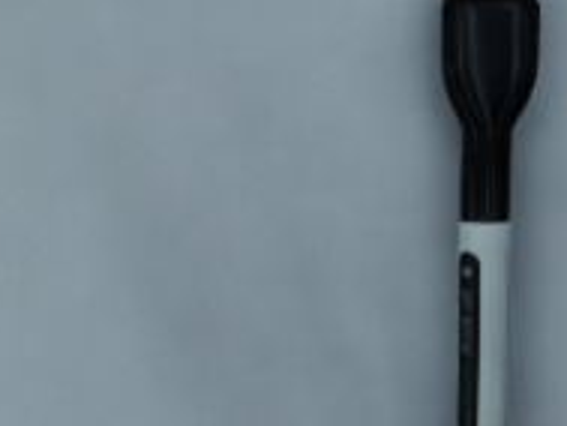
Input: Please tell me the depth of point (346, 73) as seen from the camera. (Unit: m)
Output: 0.179 m
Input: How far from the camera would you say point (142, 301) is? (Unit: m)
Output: 0.187 m
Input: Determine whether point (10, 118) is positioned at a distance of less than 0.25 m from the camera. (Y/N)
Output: Y
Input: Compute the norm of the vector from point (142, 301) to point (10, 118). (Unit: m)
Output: 0.047 m
